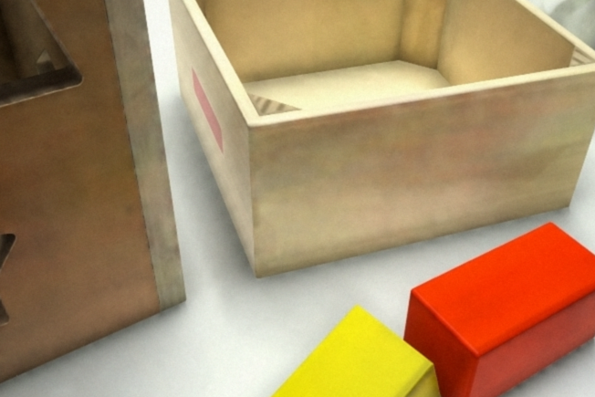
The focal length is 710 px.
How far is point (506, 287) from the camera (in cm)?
20.9
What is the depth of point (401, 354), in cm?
19.6
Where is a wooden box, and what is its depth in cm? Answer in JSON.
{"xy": [416, 124], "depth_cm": 22.8}
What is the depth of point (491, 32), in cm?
30.4
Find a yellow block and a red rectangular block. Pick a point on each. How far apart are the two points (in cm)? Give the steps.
Yellow block: pixel (359, 372), depth: about 19.7 cm
Red rectangular block: pixel (517, 329), depth: about 19.7 cm
Gap across the image: about 4.6 cm
Depth gap = 19.7 - 19.7 = 0.0 cm
Distance = sqrt(gap across the image^2 + depth gap^2) = sqrt(4.6^2 + 0.0^2) = 4.6 cm
